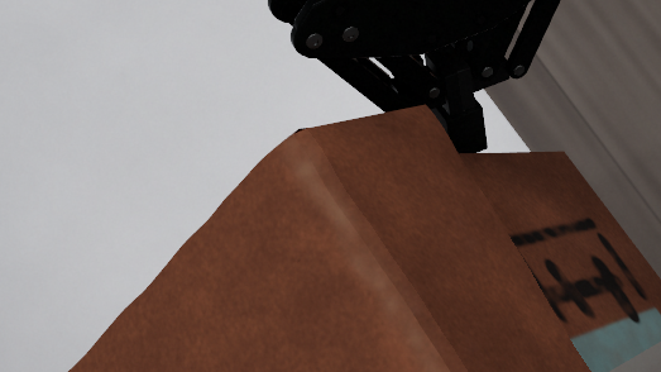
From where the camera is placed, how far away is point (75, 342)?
2.013 ft

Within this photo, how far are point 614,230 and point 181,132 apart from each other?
0.28 metres

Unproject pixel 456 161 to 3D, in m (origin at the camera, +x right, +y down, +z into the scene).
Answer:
(0.034, -0.007, 0.357)

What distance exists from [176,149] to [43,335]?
109mm

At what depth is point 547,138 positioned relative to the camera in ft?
4.62

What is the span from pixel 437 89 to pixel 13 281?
32.0 centimetres

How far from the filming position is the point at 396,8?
0.35m

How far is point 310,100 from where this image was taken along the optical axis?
2.105 feet

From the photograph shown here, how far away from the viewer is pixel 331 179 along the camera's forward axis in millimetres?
320

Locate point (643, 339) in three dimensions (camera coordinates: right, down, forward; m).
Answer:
(0.091, 0.044, 0.382)

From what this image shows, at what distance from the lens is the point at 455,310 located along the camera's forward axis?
314mm

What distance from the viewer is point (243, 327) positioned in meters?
0.33

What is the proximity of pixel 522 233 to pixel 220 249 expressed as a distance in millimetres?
92

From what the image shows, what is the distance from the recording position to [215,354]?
340mm

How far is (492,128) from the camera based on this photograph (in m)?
0.62

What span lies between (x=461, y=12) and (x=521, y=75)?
0.116 ft

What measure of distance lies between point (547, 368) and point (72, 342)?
0.34 metres

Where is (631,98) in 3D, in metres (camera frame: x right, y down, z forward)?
(0.324, -0.095, 1.413)
